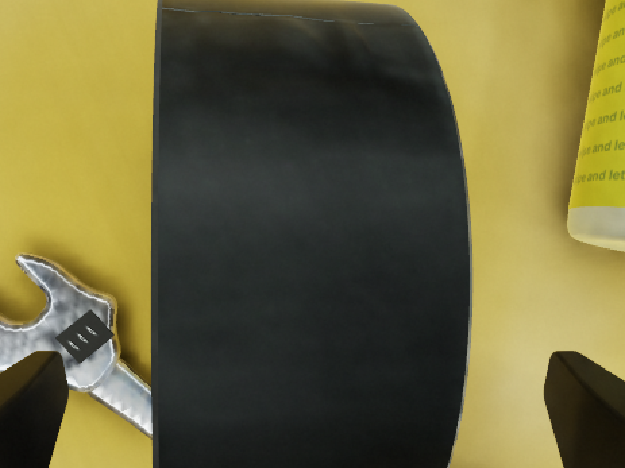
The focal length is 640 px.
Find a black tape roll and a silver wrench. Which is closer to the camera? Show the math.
Black tape roll: pixel (270, 344), depth ≈ 9.4 cm
Silver wrench: pixel (88, 352), depth ≈ 19.9 cm
Depths: 9.4 < 19.9
Closer: black tape roll
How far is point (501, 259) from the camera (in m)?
0.24
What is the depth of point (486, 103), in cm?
23.3
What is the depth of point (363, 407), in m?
0.10
